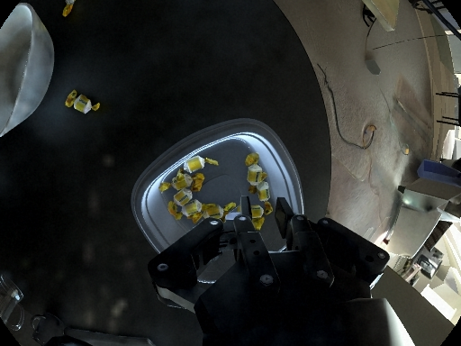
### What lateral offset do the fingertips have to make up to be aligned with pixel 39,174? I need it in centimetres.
30.8 centimetres to the left

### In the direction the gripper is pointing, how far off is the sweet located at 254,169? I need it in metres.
0.061 metres

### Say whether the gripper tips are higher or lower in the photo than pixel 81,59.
Lower

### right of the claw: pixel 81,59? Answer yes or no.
No

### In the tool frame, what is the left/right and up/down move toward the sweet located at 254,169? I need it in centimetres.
0.1 centimetres to the left, then 1.6 centimetres up

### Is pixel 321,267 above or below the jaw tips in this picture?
Below

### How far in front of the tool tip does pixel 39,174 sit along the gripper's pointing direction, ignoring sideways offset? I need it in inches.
0.4 inches

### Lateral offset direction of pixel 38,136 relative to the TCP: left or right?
Left

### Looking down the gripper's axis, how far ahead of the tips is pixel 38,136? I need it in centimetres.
1.2 centimetres

